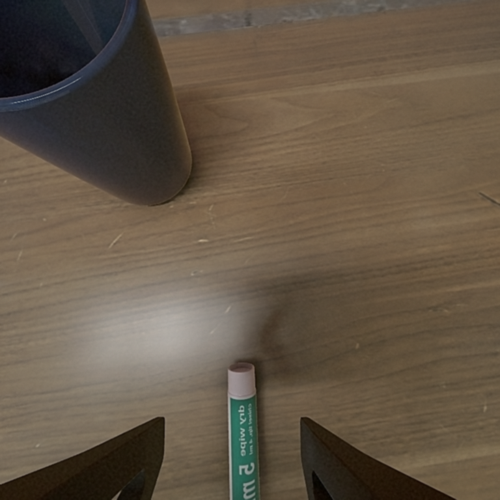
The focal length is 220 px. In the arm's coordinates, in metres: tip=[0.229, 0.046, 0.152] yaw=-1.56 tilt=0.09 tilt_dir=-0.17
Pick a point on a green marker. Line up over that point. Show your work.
Green marker: pixel (249, 459)
Going straight down, the gripper lands at: (238, 373)
Gap right in the image ≈ 0.006 m
Gap up in the image ≈ -0.047 m
Image right, in the arm's axes = (cos(yaw), sin(yaw)) = (cos(-1.56), sin(-1.56)) = (0.011, -1.000)
Image up, in the arm's axes = (-sin(yaw), cos(yaw)) = (1.000, 0.011)
Move = gap right * image right + gap up * image up = 0.006 * (0.011, -1.000) + (-0.047) * (1.000, 0.011) = (-0.047, -0.007) m
Goal = tip + move = (0.229, 0.046) + (-0.047, -0.007) = (0.182, 0.039) m
Length of the move = sqrt((-0.047)^2 + (-0.007)^2) = 0.048 m
Lined up before moving (within 0.02 m)? 0.048 >= 0.02, so no
